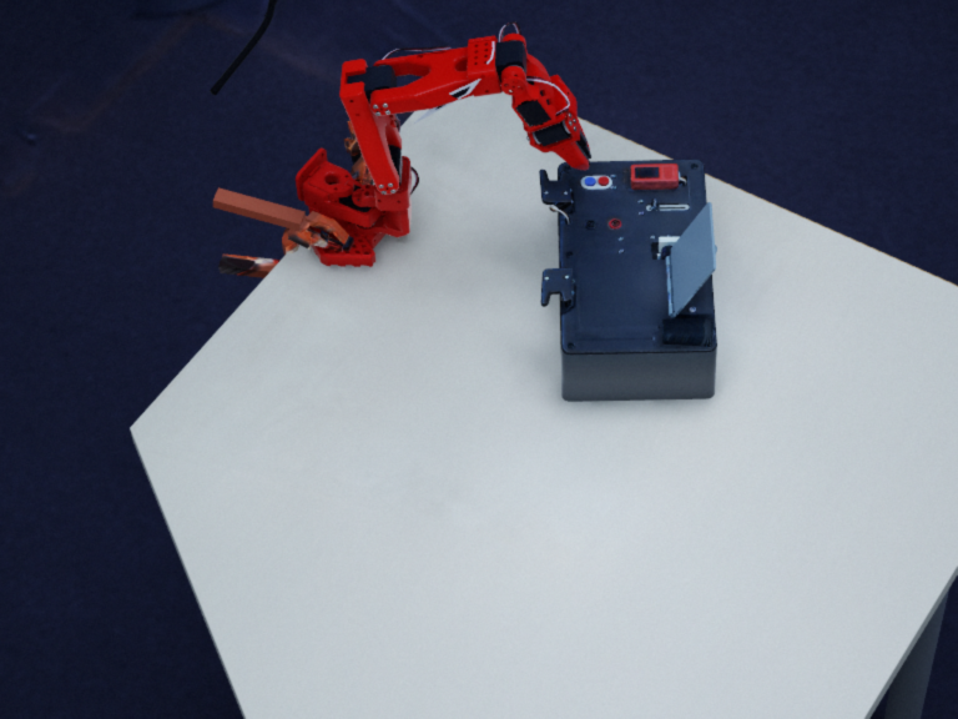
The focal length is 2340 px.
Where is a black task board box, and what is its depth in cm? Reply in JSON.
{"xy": [616, 287], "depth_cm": 236.6}
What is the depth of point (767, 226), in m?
2.512
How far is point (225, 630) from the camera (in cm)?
223.2
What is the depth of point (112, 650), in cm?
307.1
